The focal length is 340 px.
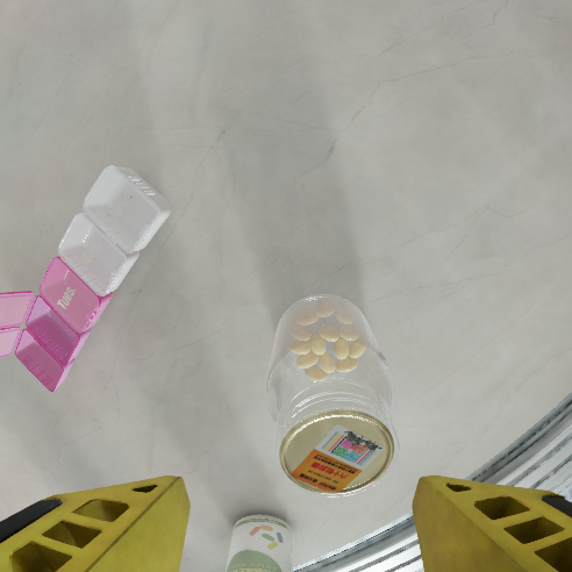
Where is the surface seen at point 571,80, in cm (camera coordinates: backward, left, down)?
(-13.3, -17.3, -13.7)

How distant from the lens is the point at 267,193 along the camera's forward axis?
165mm

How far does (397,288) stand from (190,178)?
122 mm

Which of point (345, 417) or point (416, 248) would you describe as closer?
point (345, 417)

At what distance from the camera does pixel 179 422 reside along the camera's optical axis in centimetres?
20.1

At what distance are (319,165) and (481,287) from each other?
0.364ft

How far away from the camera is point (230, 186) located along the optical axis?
0.165m

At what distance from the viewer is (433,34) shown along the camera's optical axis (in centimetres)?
13.8

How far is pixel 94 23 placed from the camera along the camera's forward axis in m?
0.142

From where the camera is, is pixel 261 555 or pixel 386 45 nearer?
pixel 386 45

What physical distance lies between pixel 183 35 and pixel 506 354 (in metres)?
0.264

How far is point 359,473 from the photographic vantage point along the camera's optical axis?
0.303 feet

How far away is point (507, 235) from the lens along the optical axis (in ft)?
0.531

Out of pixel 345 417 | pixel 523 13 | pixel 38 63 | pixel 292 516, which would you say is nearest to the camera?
pixel 345 417

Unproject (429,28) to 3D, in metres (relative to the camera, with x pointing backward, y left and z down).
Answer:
(-0.137, -0.073, -0.143)

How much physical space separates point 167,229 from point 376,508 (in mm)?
242

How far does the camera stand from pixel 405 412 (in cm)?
19.1

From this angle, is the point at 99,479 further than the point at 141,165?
Yes

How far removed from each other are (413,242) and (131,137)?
0.522 feet

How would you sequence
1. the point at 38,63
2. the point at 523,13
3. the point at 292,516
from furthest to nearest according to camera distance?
1. the point at 292,516
2. the point at 38,63
3. the point at 523,13

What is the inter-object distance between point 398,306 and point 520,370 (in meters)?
0.102

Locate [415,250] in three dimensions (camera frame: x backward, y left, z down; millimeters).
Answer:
(-168, -67, -20)

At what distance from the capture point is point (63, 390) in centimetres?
20.2
